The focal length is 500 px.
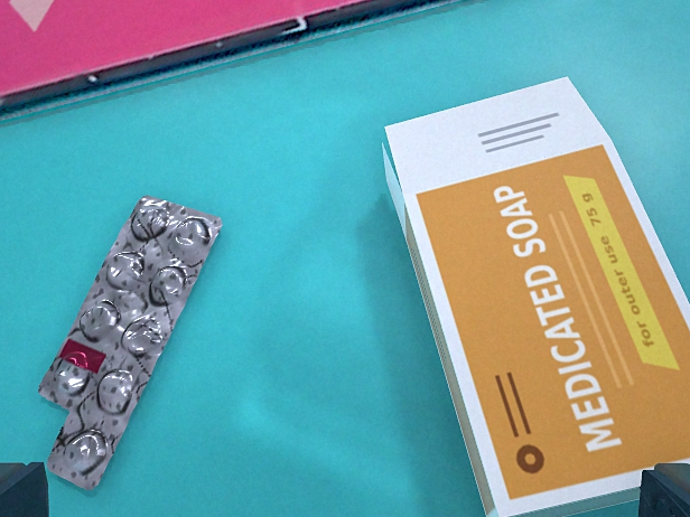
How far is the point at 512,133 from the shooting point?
14.3 cm

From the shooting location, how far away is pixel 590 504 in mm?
120

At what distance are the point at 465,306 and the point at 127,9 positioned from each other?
0.629 feet

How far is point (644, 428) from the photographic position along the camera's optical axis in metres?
0.111

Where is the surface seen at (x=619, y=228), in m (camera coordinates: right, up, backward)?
(0.070, 0.007, -0.128)

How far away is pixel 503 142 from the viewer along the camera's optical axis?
142mm

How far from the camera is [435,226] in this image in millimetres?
135

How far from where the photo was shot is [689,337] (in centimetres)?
11.6

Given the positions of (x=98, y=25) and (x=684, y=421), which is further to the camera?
(x=98, y=25)

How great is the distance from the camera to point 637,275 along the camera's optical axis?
123 millimetres

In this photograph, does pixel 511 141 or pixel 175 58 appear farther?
pixel 175 58

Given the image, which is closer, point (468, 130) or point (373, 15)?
point (468, 130)

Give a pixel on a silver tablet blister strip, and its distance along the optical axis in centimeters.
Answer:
(113, 335), 17.0 centimeters

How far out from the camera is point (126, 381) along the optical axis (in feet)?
0.532

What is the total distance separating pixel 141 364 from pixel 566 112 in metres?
0.152

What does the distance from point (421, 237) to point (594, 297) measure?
4.5 centimetres

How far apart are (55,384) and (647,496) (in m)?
0.170

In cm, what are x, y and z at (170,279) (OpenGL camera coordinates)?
(-5.9, -0.7, -17.1)
